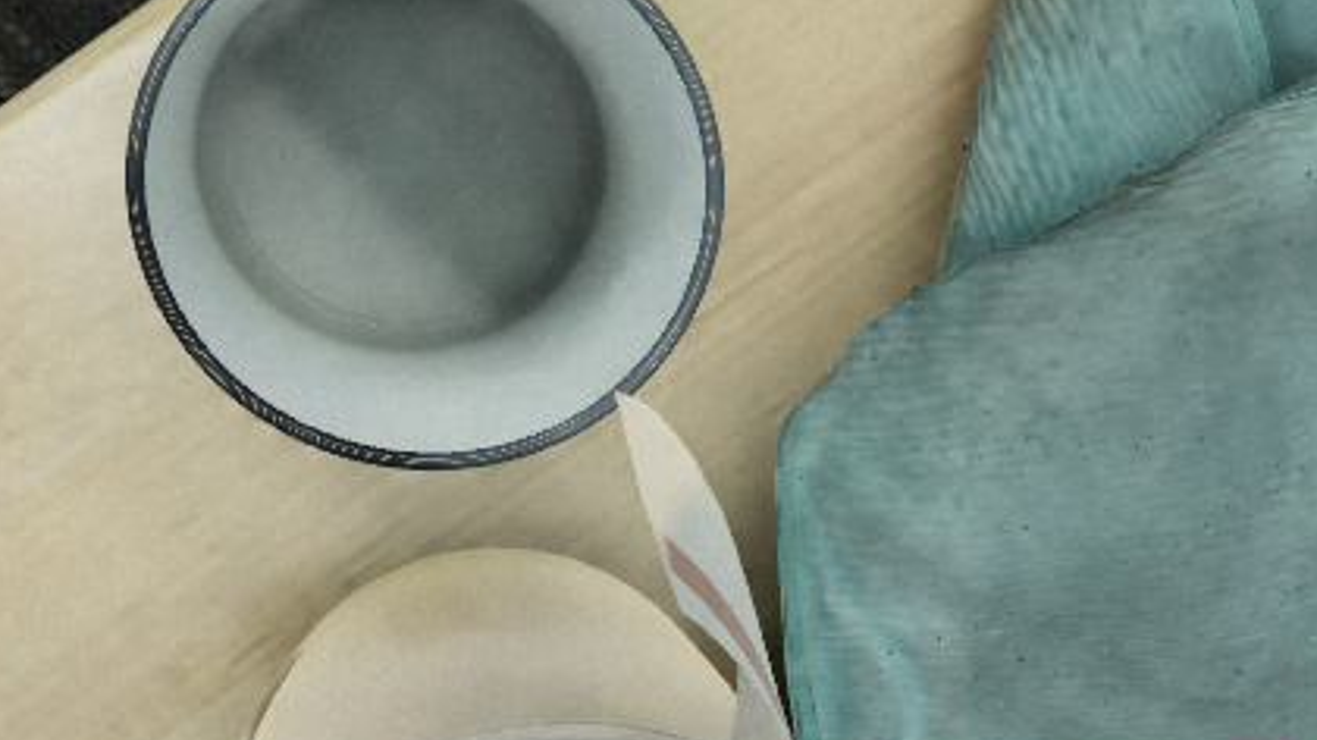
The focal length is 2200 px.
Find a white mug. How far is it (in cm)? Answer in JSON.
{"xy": [462, 83], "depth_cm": 35.8}
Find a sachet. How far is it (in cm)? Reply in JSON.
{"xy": [663, 471], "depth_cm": 19.7}
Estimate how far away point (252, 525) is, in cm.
37.2
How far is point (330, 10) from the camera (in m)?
0.354
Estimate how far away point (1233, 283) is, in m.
0.327
